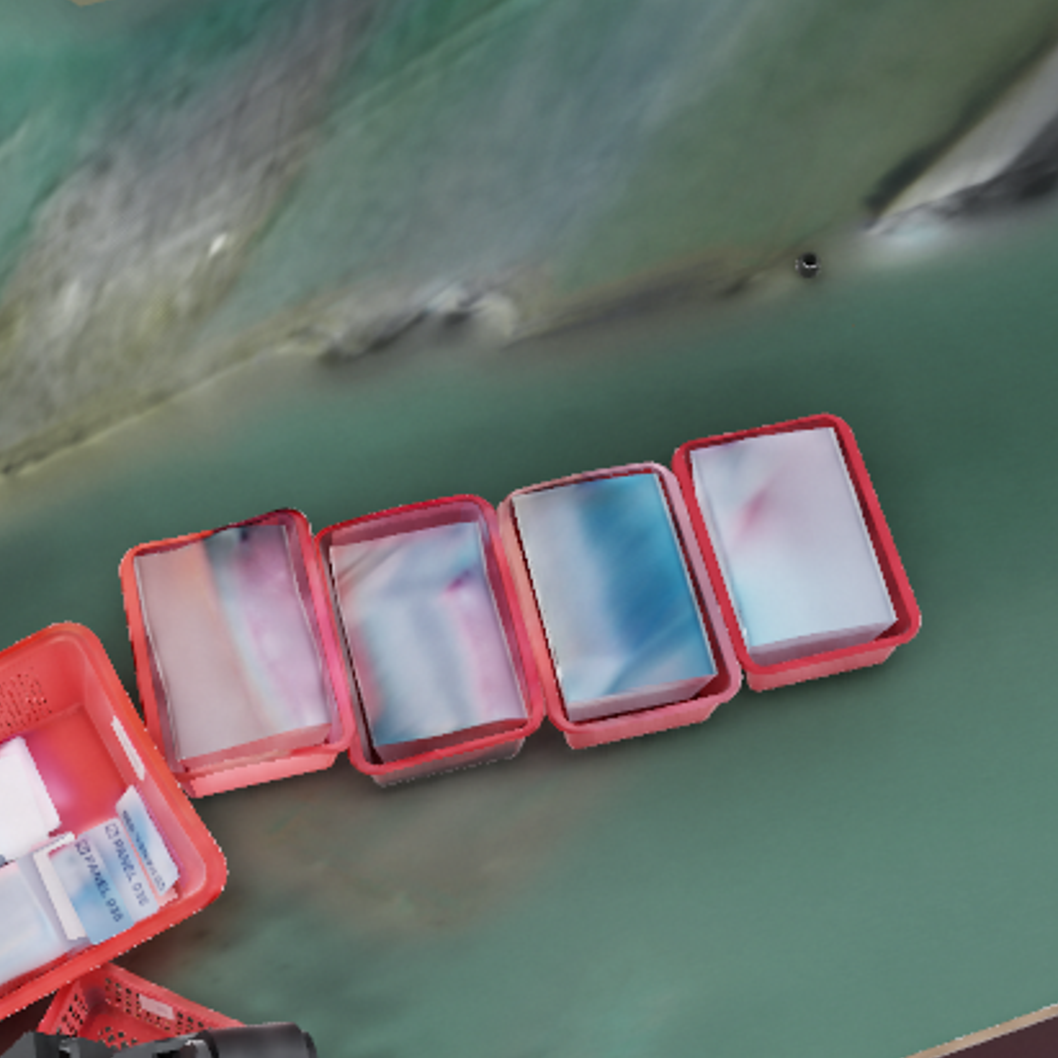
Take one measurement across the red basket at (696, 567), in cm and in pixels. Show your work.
Real size: about 22.1 cm
Edges: (587, 472), (653, 730)
Size in pixels = sqrt((653 - 587)^2 + (730 - 472)^2) = 266 px
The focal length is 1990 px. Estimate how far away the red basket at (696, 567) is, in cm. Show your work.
Depth = focal length * real size / size in pixels = 1990 * 22.1 / 266 = 165.3 cm
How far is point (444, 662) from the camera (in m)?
1.572
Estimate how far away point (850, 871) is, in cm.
157.0
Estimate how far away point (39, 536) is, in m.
1.678
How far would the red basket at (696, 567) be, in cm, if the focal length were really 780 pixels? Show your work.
Depth = focal length * real size / size in pixels = 780 * 22.1 / 266 = 64.8 cm
